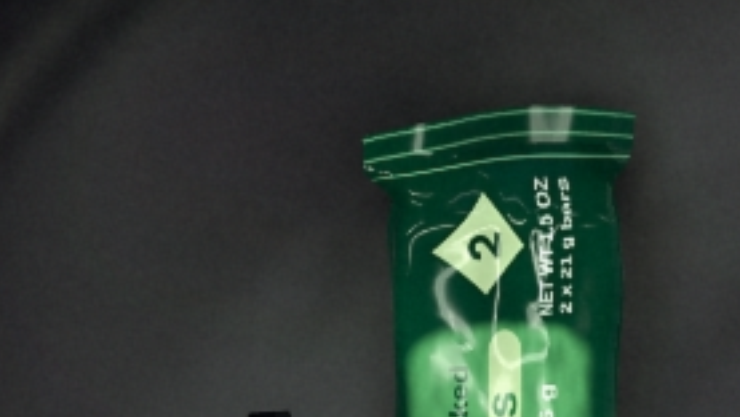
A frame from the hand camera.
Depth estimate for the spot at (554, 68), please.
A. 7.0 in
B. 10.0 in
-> A.
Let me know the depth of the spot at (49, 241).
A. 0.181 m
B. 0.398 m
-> A.
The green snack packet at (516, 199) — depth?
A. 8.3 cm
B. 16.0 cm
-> B.
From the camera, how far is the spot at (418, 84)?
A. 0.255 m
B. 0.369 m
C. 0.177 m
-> C.
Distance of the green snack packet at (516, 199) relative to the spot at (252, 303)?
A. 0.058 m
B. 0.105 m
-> A.
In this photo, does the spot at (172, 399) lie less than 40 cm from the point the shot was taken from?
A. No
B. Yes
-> B.
